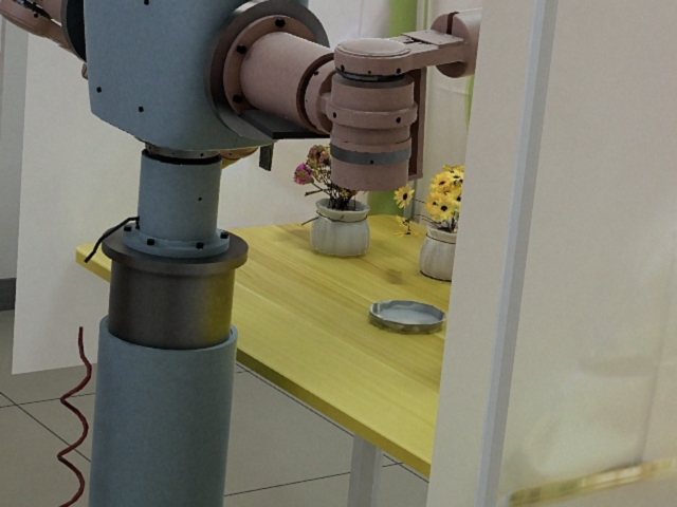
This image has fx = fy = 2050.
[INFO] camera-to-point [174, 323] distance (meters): 2.53
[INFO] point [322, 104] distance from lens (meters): 2.22
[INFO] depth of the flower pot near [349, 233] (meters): 3.18
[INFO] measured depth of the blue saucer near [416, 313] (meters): 2.95
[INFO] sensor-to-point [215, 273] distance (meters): 2.52
